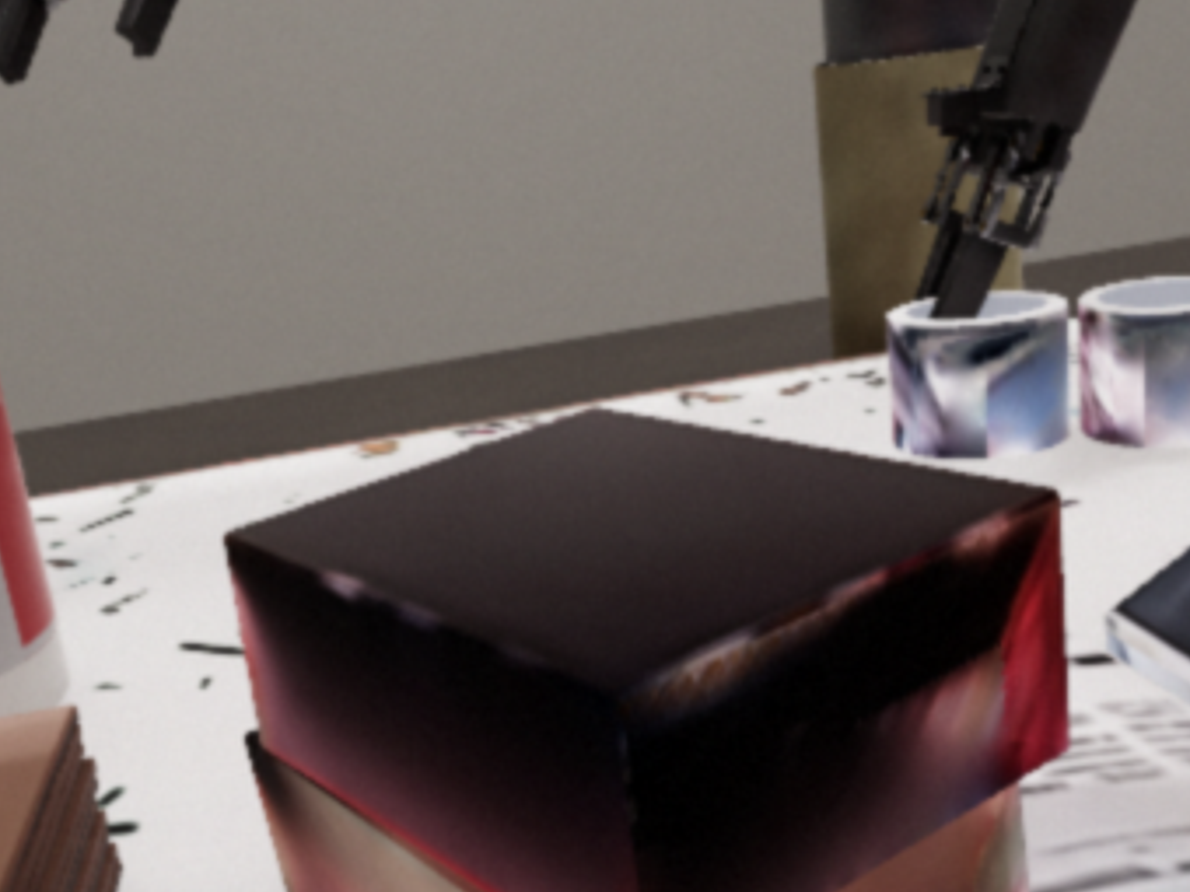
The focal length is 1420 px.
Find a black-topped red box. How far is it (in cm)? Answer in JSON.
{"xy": [894, 638], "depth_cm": 33.0}
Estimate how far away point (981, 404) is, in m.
0.766
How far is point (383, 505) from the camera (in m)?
0.430
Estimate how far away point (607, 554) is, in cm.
36.0
